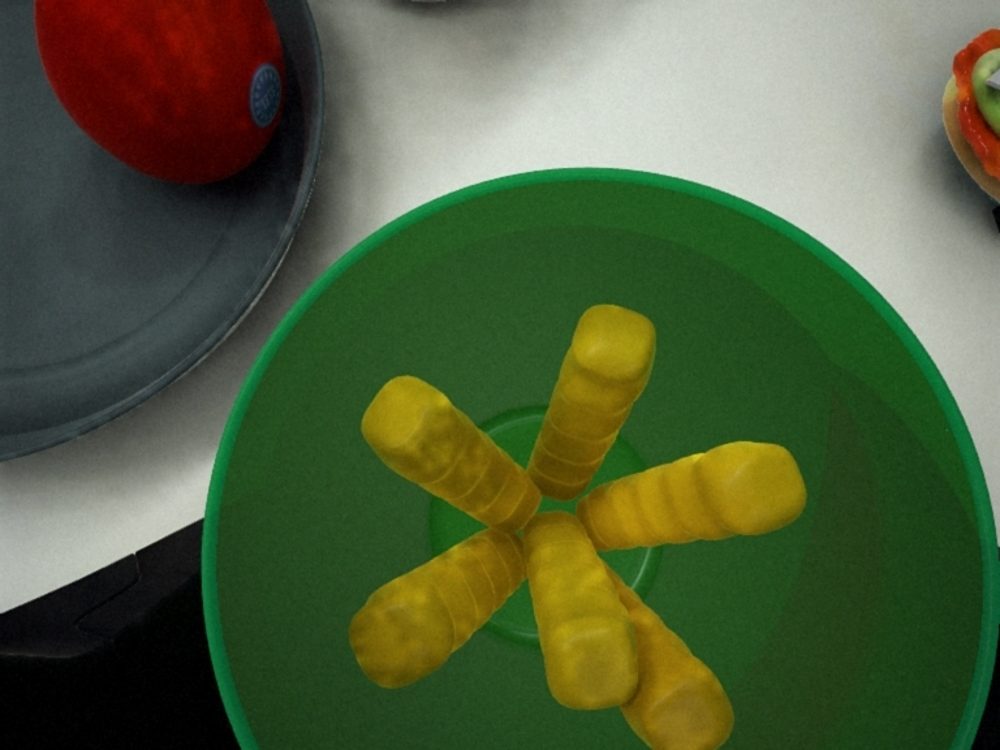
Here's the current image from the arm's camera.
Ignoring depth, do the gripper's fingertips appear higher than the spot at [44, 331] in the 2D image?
no
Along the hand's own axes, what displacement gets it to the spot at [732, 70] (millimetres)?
right 84 mm, up 79 mm, forward 214 mm
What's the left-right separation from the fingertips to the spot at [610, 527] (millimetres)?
right 12 mm
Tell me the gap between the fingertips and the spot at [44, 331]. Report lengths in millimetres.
235 mm
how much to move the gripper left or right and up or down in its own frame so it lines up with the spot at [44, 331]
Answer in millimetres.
left 183 mm, down 15 mm
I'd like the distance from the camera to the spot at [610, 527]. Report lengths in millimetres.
128 mm
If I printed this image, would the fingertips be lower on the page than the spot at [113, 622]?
no
